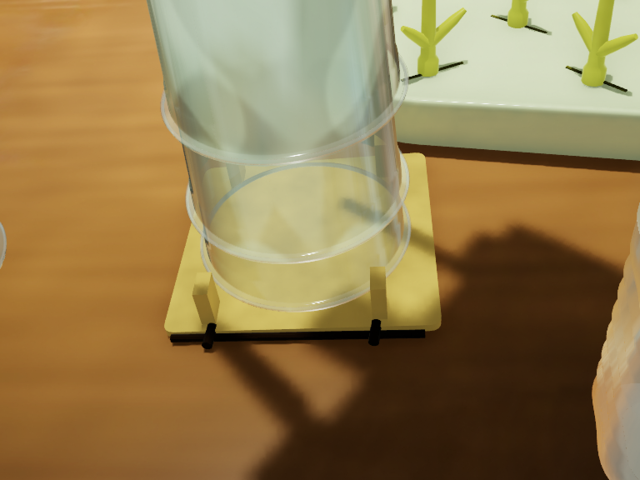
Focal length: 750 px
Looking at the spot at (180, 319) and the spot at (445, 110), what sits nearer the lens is the spot at (180, 319).
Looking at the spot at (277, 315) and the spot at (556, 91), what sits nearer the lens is the spot at (277, 315).
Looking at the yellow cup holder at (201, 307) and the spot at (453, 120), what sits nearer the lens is the yellow cup holder at (201, 307).
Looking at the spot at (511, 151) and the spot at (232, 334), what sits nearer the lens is the spot at (232, 334).
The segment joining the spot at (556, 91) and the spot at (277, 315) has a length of 18 centimetres.
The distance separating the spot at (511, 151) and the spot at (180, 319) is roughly 18 centimetres.
